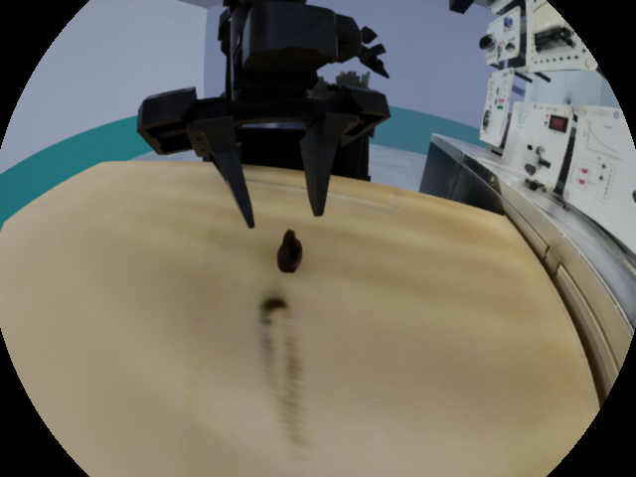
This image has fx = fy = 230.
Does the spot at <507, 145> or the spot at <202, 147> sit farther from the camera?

spot at <507, 145>

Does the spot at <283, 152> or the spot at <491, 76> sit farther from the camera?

spot at <491, 76>

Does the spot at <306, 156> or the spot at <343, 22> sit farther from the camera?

spot at <306, 156>

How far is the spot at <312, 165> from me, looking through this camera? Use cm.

17

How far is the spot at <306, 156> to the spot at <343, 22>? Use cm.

11

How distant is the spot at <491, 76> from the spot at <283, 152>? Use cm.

100

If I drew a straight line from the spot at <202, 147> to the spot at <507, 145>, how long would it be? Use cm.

91

